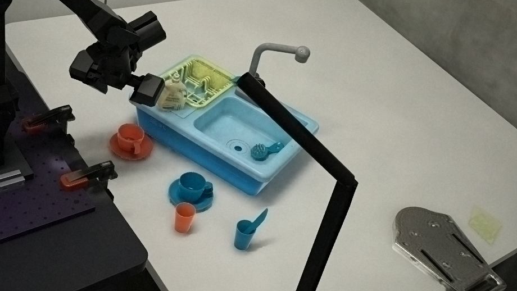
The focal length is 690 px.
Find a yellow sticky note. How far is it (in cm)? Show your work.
Location: (486, 231)
Edges: (470, 216), (496, 234)
Size in pixels = √((496 − 470)² + (234 − 216)²) = 32 px
Actual size ≈ 7.3 cm
Depth = focal length × actual size ÷ size in pixels = 690 × 7.3 ÷ 32 = 157.4 cm
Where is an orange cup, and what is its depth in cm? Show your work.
Location: (182, 212)
Edges: (183, 233), (186, 202)
Size in pixels = √((186 − 183)² + (233 − 202)²) = 31 px
Actual size ≈ 6.2 cm
Depth = focal length × actual size ÷ size in pixels = 690 × 6.2 ÷ 31 = 138.0 cm
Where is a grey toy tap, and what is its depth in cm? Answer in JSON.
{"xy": [302, 53], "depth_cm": 156.3}
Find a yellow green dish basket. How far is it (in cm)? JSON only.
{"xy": [212, 79], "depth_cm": 174.5}
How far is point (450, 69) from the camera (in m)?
2.235
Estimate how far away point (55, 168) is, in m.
1.316
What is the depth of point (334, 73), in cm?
207.2
